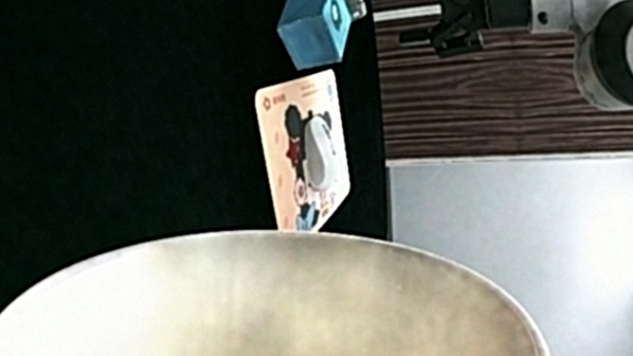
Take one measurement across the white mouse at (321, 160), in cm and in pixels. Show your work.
True span ≈ 10.1 cm
Edge pixels: (319, 116), (324, 191)
Apparent span = √((324 − 319)² + (191 − 116)²) = 75 px
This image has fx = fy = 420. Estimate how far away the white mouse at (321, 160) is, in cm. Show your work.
Distance from the camera = focal length × true span ÷ apparent span = 420 × 10.1 ÷ 75 = 56.6 cm
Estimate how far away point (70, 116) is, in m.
0.239
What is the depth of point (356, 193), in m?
0.747
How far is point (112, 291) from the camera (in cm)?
7.2
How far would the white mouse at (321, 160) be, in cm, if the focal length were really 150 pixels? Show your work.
Distance from the camera = focal length × true span ÷ apparent span = 150 × 10.1 ÷ 75 = 20.2 cm
